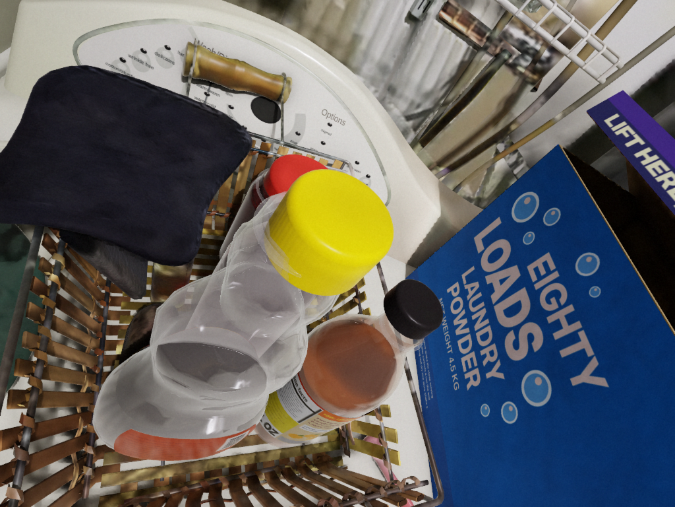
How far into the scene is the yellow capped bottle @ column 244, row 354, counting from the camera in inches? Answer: 5.3 inches.
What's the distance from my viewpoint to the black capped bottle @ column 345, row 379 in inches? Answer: 8.2 inches.
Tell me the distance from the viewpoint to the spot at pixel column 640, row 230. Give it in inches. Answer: 15.8 inches.
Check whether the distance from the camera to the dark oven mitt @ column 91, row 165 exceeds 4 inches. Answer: Yes.
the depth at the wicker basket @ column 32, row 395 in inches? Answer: 7.1 inches.
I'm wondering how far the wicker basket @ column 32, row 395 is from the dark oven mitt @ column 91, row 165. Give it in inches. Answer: 5.4 inches.
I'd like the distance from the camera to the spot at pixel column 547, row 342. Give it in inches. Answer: 11.3 inches.
